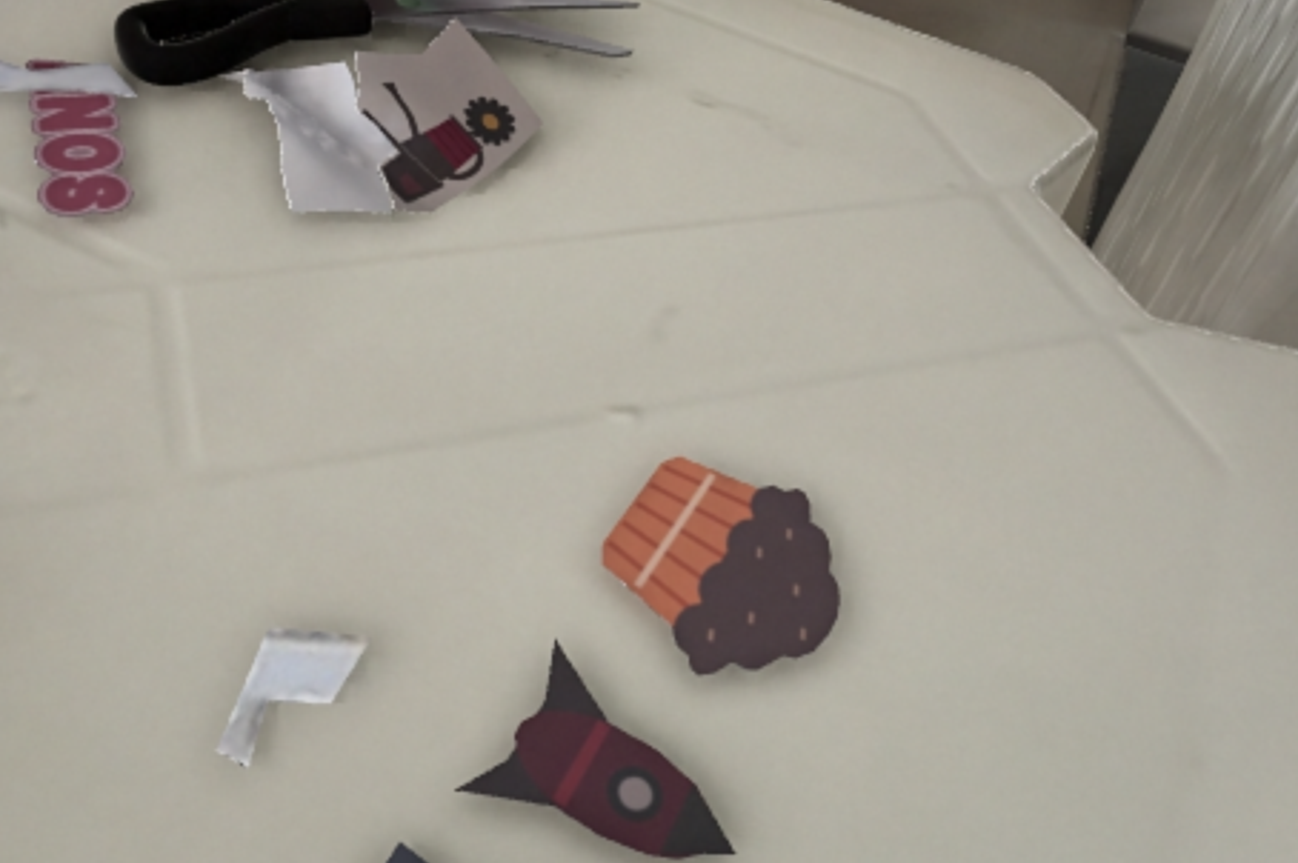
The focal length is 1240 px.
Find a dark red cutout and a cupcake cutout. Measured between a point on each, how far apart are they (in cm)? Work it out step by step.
Dark red cutout: at (661, 818), depth ≈ 20.8 cm
Cupcake cutout: at (719, 535), depth ≈ 25.3 cm
Offset across the image ≈ 4.0 cm
Depth offset = 25.3 - 20.8 = 4.5 cm
Straight-line distance = √(offset across the image² + depth offset²) = √(4.0² + 4.5²) = 6.0 cm
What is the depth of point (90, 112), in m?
0.32
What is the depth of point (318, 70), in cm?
33.5
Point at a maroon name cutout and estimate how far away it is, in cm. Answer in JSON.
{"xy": [72, 127], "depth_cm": 31.7}
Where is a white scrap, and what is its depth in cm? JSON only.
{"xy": [310, 675], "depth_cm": 21.8}
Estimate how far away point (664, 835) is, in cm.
20.6
